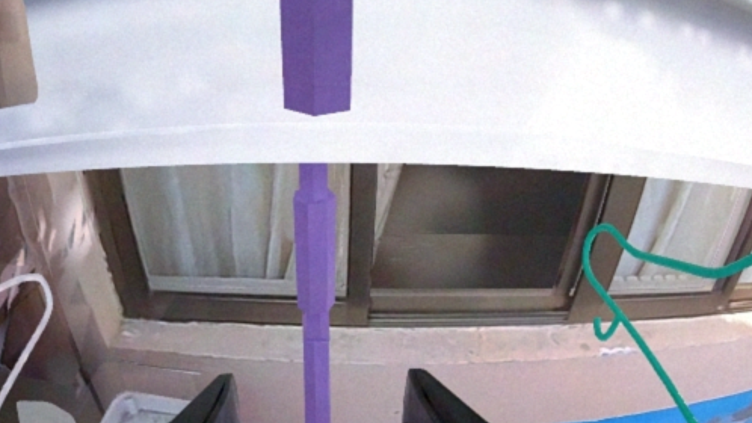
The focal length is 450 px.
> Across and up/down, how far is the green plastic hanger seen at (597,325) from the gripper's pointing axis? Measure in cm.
right: 22.1 centimetres / down: 11.1 centimetres
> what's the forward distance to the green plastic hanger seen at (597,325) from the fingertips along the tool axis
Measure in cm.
16.7 centimetres
